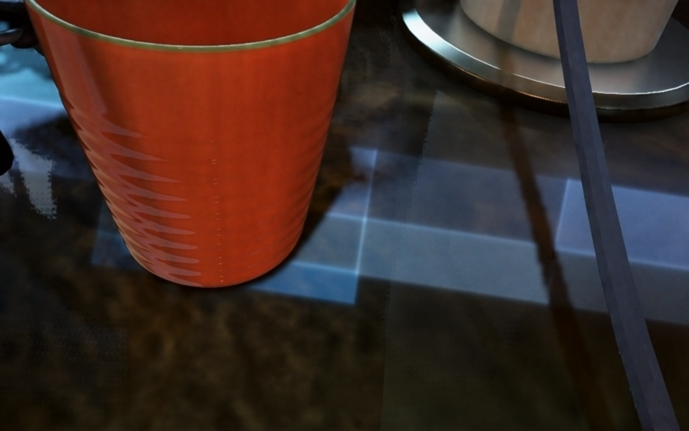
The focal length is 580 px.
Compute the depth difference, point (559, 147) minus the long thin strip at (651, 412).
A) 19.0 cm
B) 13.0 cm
B
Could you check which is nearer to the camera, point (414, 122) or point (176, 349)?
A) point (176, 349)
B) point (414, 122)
A
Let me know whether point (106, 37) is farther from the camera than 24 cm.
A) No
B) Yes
A
